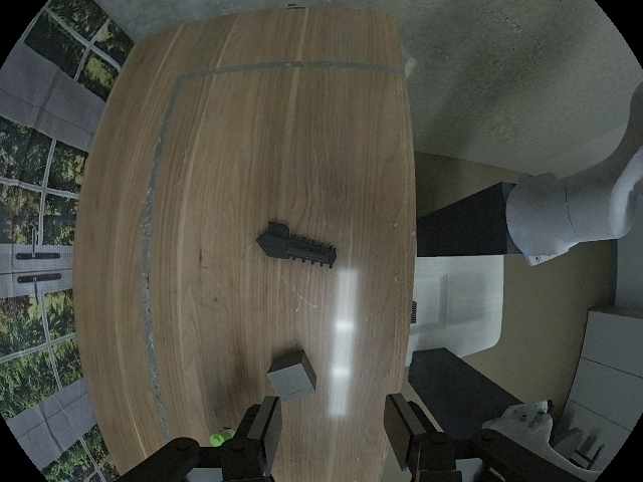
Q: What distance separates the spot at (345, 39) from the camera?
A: 16.1 inches.
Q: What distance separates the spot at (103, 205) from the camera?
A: 15.3 inches.
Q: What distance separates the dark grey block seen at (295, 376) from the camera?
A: 12.2 inches.
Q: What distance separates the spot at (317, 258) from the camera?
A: 14.0 inches.
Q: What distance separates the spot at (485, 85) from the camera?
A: 24.3 inches.
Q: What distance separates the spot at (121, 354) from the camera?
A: 14.4 inches.
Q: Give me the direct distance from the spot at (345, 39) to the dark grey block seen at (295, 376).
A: 24.6 inches.
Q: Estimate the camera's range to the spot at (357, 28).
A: 16.2 inches.
